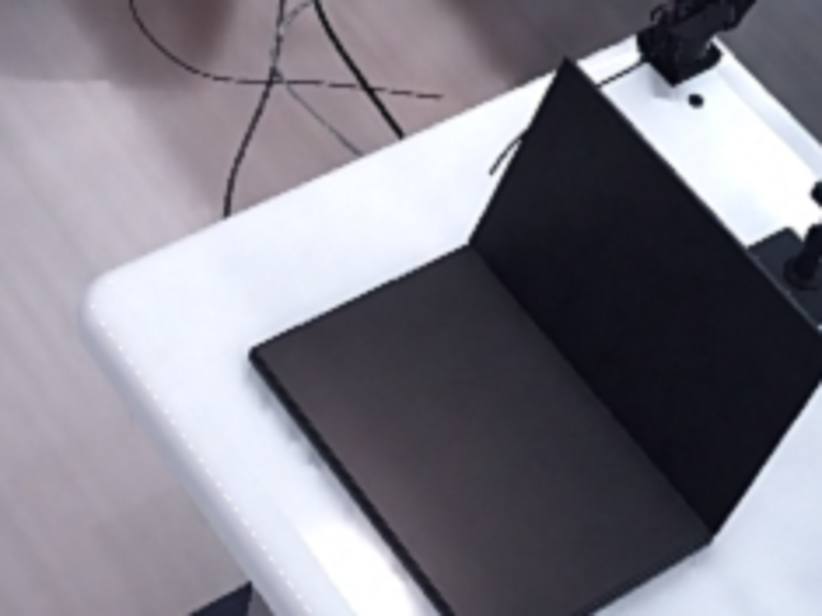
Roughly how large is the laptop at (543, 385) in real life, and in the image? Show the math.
True size ≈ 40.8 cm
Opposite edges: (381, 536), (723, 220)
Size in the image = √((723 − 381)² + (536 − 220)²) = 466 px
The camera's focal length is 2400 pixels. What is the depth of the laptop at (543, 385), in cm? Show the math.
Depth = focal length × true size / size in the image = 2400 × 40.8 / 466 = 210.1 cm
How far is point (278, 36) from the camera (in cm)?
347.7
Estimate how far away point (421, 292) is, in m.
2.29
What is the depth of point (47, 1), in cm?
349.4
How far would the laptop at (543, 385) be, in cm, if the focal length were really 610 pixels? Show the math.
Depth = focal length × true size / size in the image = 610 × 40.8 / 466 = 53.4 cm
